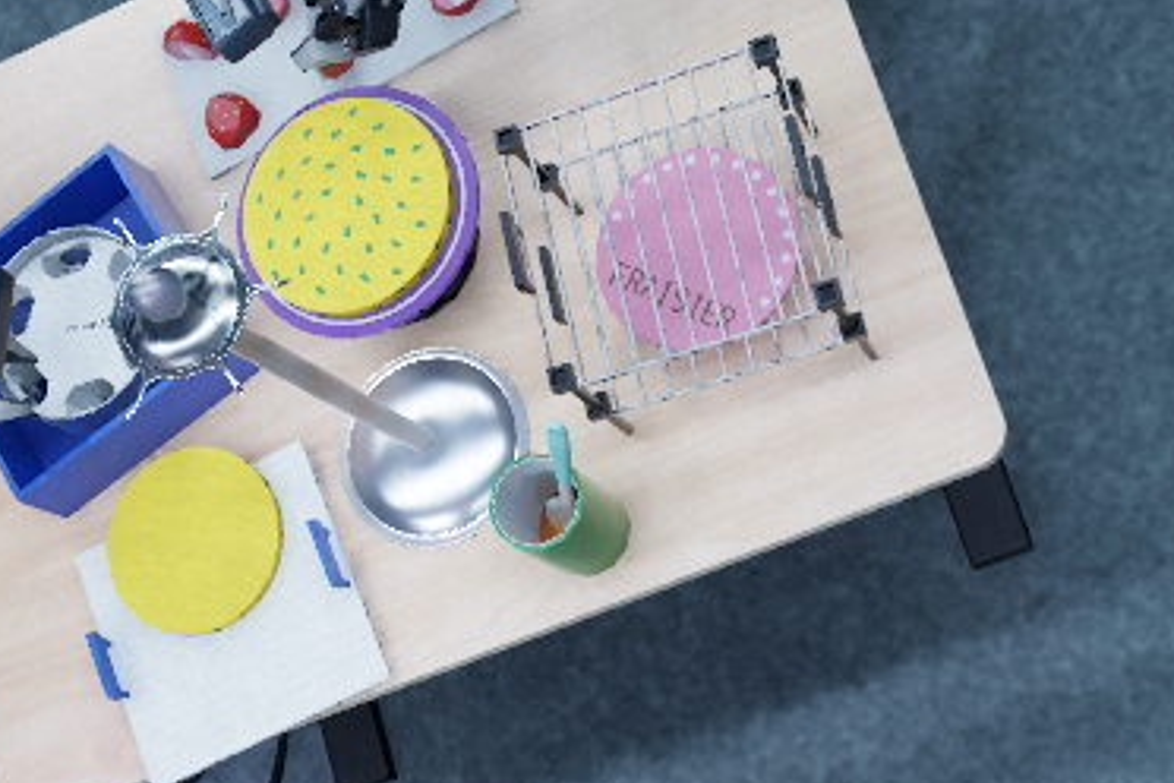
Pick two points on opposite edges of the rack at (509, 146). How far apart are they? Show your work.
Actual size ≈ 19.8 cm
Opposite edges: (511, 274), (813, 181)
Size in pixels = √((813 - 511)² + (274 - 181)²) = 316 px
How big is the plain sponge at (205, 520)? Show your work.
Actual size ≈ 13.9 cm
Opposite edges: (152, 628), (237, 457)
Size in pixels = √((237 - 152)² + (628 - 457)²) = 191 px
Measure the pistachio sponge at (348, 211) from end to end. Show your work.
Actual size ≈ 15.8 cm
Opposite edges: (348, 97), (348, 315)
Size in pixels = 315 - 97 = 218 px
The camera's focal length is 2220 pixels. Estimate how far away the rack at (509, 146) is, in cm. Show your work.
Depth = focal length · actual size / size in pixels = 2220 · 19.8 / 316 = 139.1 cm
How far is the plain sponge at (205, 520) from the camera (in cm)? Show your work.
Depth = focal length · actual size / size in pixels = 2220 · 13.9 / 191 = 161.6 cm
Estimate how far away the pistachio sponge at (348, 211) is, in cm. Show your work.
Depth = focal length · actual size / size in pixels = 2220 · 15.8 / 218 = 160.9 cm
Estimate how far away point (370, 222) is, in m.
1.54
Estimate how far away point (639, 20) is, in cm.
160.9
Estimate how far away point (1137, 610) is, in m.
2.00
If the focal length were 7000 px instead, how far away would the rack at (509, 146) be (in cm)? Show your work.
Depth = focal length · actual size / size in pixels = 7000 · 19.8 / 316 = 438.6 cm
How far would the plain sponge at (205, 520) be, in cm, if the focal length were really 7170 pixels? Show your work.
Depth = focal length · actual size / size in pixels = 7170 · 13.9 / 191 = 521.8 cm
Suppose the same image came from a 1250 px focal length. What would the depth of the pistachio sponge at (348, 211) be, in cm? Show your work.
Depth = focal length · actual size / size in pixels = 1250 · 15.8 / 218 = 90.6 cm
